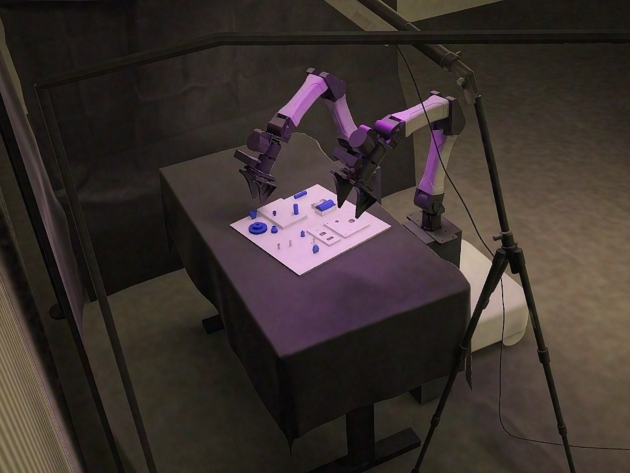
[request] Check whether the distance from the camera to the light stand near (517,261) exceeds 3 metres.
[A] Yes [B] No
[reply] [B] No
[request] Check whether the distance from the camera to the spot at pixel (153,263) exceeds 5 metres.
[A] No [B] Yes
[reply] [A] No
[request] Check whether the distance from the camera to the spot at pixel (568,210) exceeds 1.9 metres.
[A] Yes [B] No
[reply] [A] Yes
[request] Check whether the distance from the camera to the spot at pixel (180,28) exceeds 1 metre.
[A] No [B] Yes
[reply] [B] Yes
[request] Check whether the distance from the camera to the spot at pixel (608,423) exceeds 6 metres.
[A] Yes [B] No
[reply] [B] No
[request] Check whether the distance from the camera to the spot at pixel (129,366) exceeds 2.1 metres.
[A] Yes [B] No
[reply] [A] Yes
